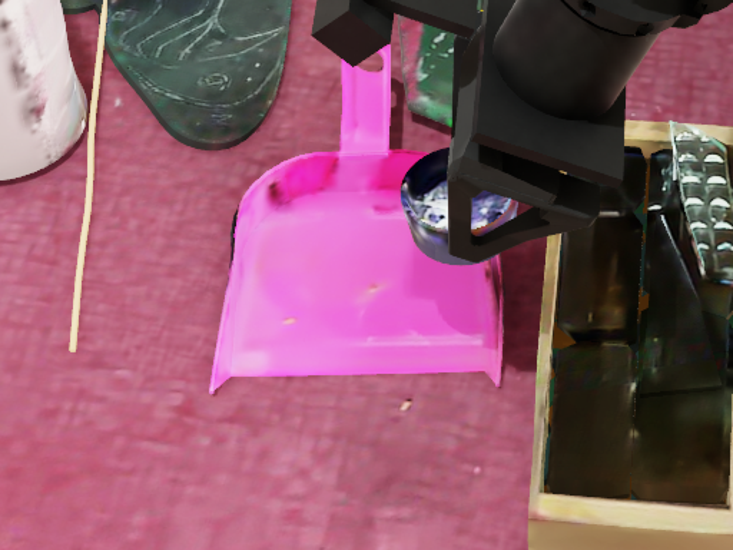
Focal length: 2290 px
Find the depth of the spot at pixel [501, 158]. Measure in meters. roughly 0.947 m
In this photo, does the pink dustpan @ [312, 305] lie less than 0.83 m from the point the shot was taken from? no
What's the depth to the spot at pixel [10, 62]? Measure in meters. roughly 1.108 m
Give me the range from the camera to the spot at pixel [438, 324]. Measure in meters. roughly 1.091 m
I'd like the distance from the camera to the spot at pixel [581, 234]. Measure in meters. roughly 1.082 m
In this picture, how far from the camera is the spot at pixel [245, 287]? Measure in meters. roughly 1.113 m
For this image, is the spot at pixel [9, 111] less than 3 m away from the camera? yes
